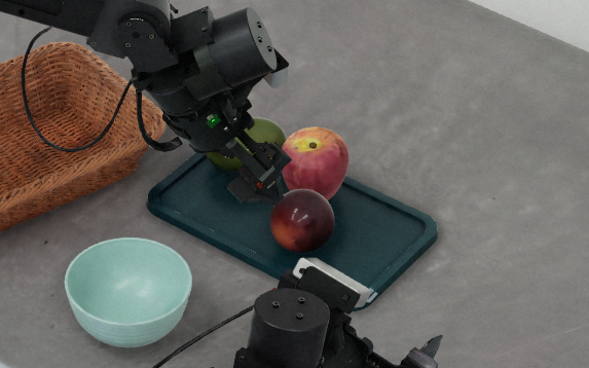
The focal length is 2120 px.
Q1. Measured from the camera, is the spot at [197, 135] farther than the spot at [417, 121]? Write 1 for yes and 0 for no.
A1. 0

Q2. At what distance from the camera does the dark purple fruit @ [313, 230] appear? Report lengths in metres. Roughly is fine.
A2. 2.1

Q3. Tell me the distance between the camera and the spot at [184, 304]. Report lengths in metres. Roughly is fine.
A3. 2.0

